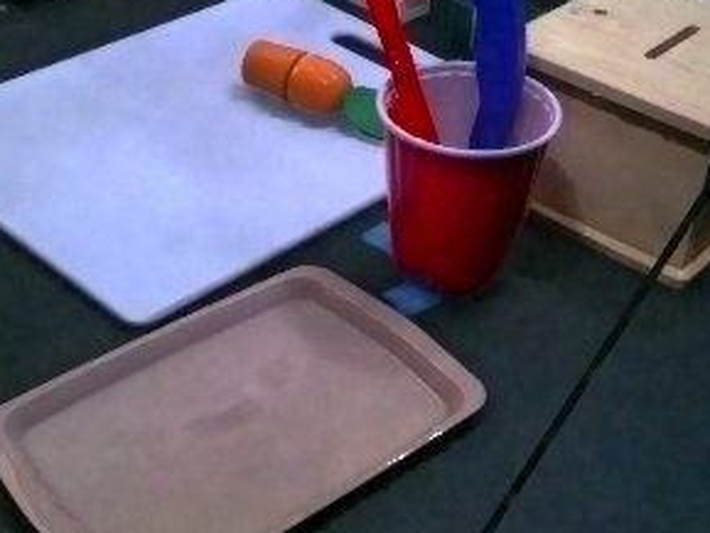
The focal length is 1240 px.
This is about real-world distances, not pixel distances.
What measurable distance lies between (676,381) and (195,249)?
28.2 centimetres

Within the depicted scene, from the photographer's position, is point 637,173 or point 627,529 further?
point 637,173

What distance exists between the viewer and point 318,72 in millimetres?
833

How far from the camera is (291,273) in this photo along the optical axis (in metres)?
0.701

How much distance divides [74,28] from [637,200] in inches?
18.59

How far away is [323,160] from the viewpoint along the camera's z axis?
81.0cm

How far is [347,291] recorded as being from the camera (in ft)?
2.269

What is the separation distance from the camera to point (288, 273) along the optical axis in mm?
701

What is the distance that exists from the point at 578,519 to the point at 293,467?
0.448 feet

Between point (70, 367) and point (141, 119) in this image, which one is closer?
point (70, 367)

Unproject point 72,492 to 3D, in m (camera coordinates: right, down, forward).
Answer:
(-0.131, 0.105, 0.577)

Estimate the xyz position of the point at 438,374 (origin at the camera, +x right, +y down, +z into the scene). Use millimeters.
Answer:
(43, 56, 642)

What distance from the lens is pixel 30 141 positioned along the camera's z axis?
81.4 cm

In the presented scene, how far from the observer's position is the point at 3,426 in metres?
0.596

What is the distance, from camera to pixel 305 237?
29.24 inches

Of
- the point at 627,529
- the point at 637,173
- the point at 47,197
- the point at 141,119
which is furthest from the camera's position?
the point at 141,119

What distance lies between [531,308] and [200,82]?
12.55 inches

